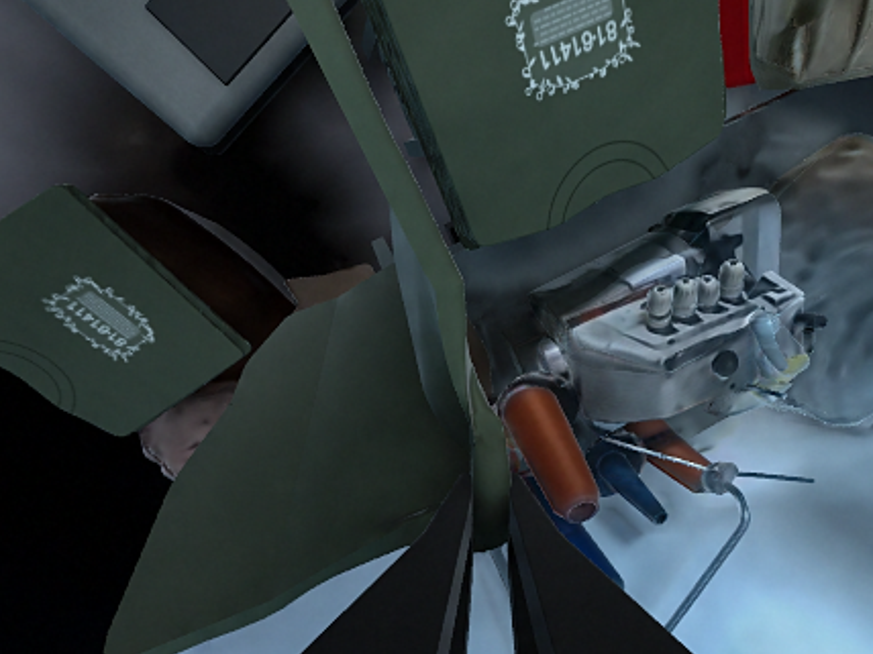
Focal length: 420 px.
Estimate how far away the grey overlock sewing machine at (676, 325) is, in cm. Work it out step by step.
Actual size: about 28.6 cm
Edge pixels: (553, 378), (785, 280)
Size in the image = sqrt((785 - 553)^2 + (378 - 280)^2) = 252 px
Depth = focal length * actual size / size in the image = 420 * 28.6 / 252 = 47.7 cm
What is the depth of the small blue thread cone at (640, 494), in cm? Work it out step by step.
Actual size: about 13.5 cm
Edge pixels: (602, 456), (666, 520)
Size in the image = sqrt((666 - 602)^2 + (520 - 456)^2) = 91 px
Depth = focal length * actual size / size in the image = 420 * 13.5 / 91 = 62.3 cm
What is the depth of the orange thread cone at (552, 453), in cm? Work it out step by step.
Actual size: about 17.6 cm
Edge pixels: (520, 389), (586, 521)
Size in the image = sqrt((586 - 520)^2 + (521 - 389)^2) = 148 px
Depth = focal length * actual size / size in the image = 420 * 17.6 / 148 = 49.9 cm
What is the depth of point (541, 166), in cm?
39.2
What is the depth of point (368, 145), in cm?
7.4
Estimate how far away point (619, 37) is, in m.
0.366
